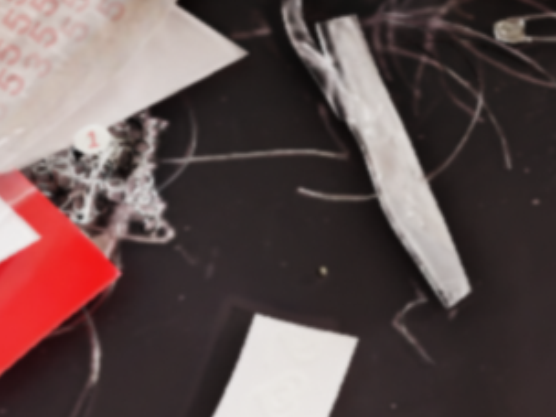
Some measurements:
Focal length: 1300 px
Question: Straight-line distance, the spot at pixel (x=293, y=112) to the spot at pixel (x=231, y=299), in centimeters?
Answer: 4.9

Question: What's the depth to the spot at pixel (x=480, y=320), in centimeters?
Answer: 27.3

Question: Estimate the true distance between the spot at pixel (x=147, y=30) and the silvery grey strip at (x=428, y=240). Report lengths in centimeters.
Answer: 8.6

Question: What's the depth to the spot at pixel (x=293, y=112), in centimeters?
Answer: 30.2

